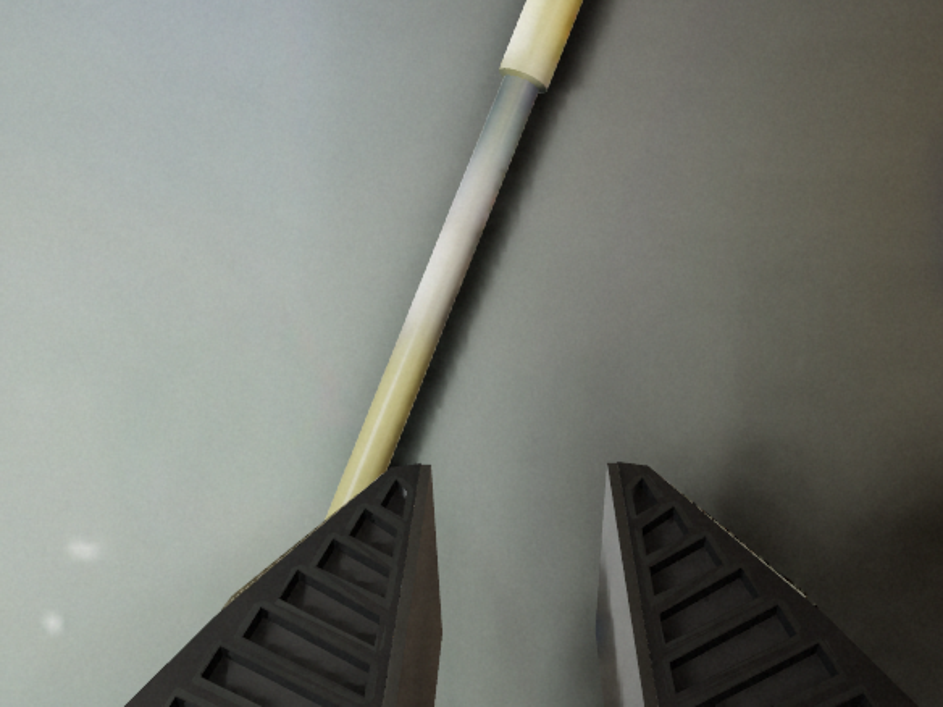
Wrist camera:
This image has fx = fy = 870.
Before grasping the spot at pixel [322, 200], what lateral and vertical alignment move is needed? Use a full sentence.
Centering the claw on the spot at pixel [322, 200] means moving it 31mm to the left and 20mm up.
Per the end effector's camera, does it need to go up or down to point at the spot at pixel [590, 220]? Use a full sentence.
Judging by the wrist camera, the tool tip reaches alignment with the spot at pixel [590, 220] by moving up.
how far is the spot at pixel [46, 2] off the gripper centerline, left or right? Use a full sentence.
The TCP must translate sideways to align with the spot at pixel [46, 2], by 75mm to the left.
Check whether the end effector's approach axis comes within 38mm of the cream precision knife @ [381, 426].
yes
Which direction and how far sideways to align the fingertips with the spot at pixel [590, 220]? Use a full sentence.
The left/right gap between the gripper fingers and the spot at pixel [590, 220] measures 11mm to the right.
Estimate how much forward motion is left before the fingertips come level with the cream precision knife @ [381, 426]. Use a full sentence.
The along-axis distance from the fingertips to the cream precision knife @ [381, 426] works out to 30mm.
